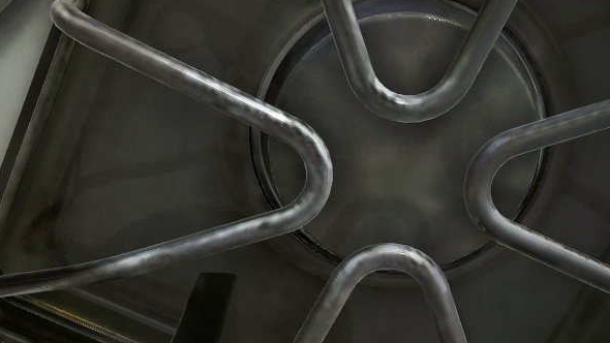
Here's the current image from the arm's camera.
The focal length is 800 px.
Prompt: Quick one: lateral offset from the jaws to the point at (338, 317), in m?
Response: It comes to 0.020 m to the left.

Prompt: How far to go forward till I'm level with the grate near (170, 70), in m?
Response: It's 0.056 m.

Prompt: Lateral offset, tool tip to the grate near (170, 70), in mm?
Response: Should be 68 mm to the left.

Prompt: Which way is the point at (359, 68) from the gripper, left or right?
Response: Left, as far as I can tell.

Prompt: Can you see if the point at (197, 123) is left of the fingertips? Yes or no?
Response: yes

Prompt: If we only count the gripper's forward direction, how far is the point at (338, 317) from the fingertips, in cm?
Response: Still 11.3 cm.

